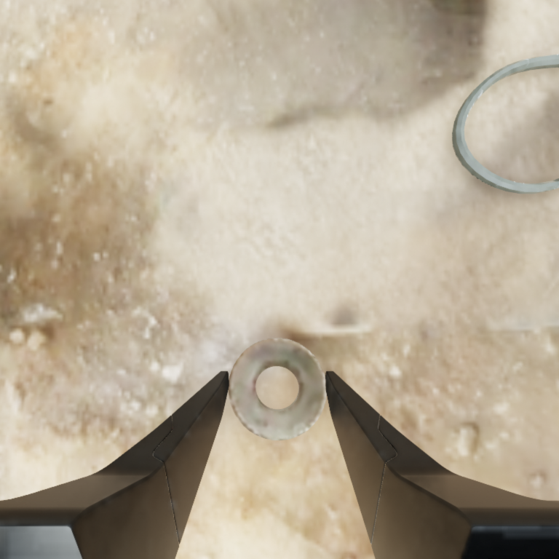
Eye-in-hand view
* **the grinder power cord at pixel 465,157 distance to camera:** 11.7 centimeters
* **the spot at 185,465 z distance from camera:** 6.5 centimeters
* **the spot at 383,439 depth from viewpoint:** 6.2 centimeters
* **distance the grinder power cord at pixel 465,157 to the spot at 248,367:** 18.5 centimeters
* **the spot at 256,370 range from camera:** 10.7 centimeters
* **the small grey disc at pixel 240,377 ↔ the spot at 505,538 distance:** 9.8 centimeters
